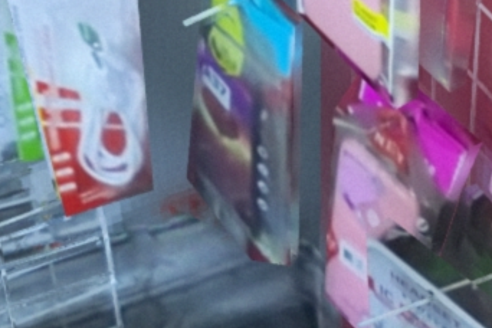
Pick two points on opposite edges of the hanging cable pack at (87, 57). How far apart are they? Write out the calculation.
True size: about 7.0 cm
Endpoints: (27, 74), (140, 43)
Apparent size = sqrt((140 - 27)^2 + (74 - 43)^2) = 117 px
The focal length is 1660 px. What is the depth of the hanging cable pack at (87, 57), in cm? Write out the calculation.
Depth = focal length * true size / apparent size = 1660 * 7.0 / 117 = 99.3 cm
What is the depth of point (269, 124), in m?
1.087
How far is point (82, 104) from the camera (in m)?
1.013
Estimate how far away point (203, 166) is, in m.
1.133
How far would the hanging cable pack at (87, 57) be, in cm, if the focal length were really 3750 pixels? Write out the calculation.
Depth = focal length * true size / apparent size = 3750 * 7.0 / 117 = 224.4 cm
